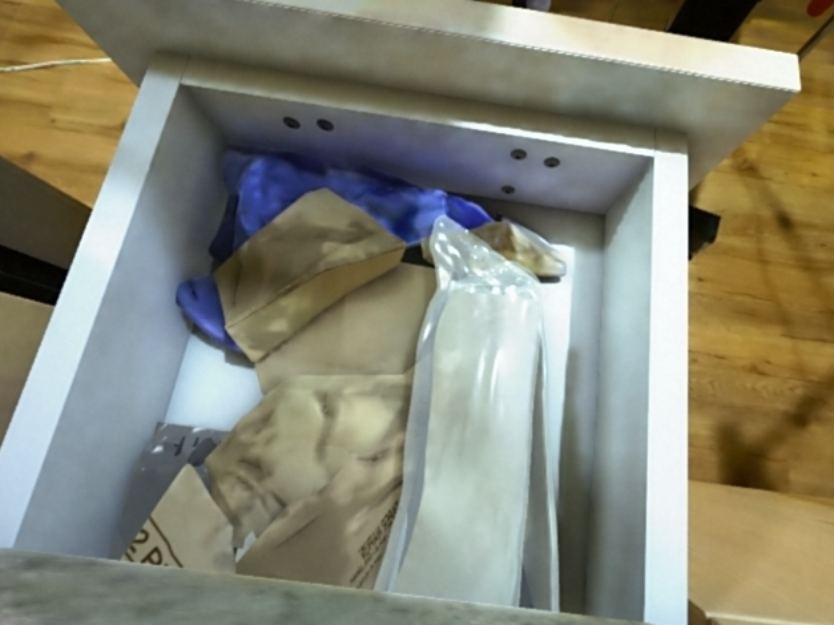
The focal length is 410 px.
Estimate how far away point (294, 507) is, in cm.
17.1
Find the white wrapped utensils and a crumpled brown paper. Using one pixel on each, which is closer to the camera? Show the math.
White wrapped utensils: at (480, 404), depth ≈ 17.3 cm
Crumpled brown paper: at (319, 317), depth ≈ 20.2 cm
Depths: 17.3 < 20.2
Closer to the camera: white wrapped utensils
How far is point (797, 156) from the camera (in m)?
1.132
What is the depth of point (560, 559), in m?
0.196
